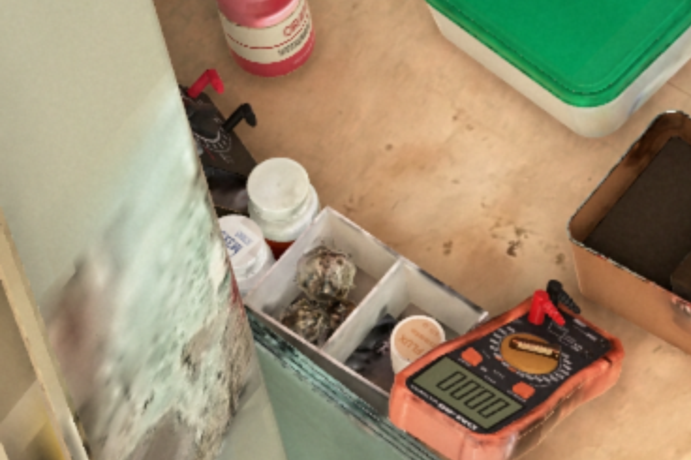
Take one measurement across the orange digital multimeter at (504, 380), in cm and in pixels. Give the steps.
Real size ≈ 9.0 cm
Opposite edges: (460, 336), (553, 428)
Size in pixels = √((553 - 460)² + (428 - 336)²) = 131 px
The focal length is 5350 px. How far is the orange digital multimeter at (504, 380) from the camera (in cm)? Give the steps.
Depth = focal length × real size / size in pixels = 5350 × 9.0 / 131 = 367.6 cm
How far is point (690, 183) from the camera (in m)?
3.690
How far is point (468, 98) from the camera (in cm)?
380.1
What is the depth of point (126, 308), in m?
3.418
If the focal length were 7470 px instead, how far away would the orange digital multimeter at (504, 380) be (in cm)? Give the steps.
Depth = focal length × real size / size in pixels = 7470 × 9.0 / 131 = 513.2 cm
